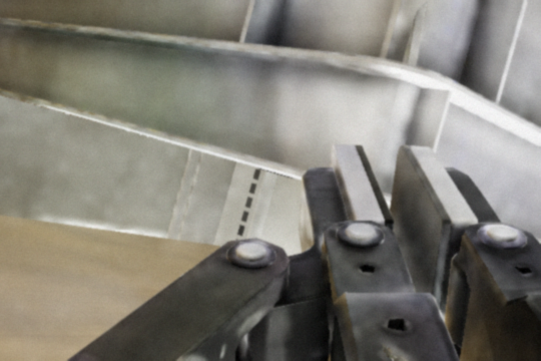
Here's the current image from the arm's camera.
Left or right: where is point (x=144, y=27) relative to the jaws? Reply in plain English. Easy: left.
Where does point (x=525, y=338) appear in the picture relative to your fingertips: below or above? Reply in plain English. Point (x=525, y=338) appears below the fingertips in the picture.
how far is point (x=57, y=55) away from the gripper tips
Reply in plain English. Around 29.0 cm to point (x=57, y=55).
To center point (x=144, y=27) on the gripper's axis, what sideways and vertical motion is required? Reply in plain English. It's 7.2 cm left and 2.0 cm down in the gripper's frame.
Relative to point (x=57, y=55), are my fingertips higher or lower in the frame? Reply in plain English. The fingertips are lower in the frame.
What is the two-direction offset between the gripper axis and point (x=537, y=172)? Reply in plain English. You'd move 10.4 cm right and 6.5 cm down.
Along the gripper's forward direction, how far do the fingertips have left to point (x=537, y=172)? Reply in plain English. Roughly 14.3 cm ahead of the tips.
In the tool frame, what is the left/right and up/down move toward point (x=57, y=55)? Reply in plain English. Go 12.7 cm left and 4.6 cm down.
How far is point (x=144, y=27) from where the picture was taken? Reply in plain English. Looks like 36.9 cm.
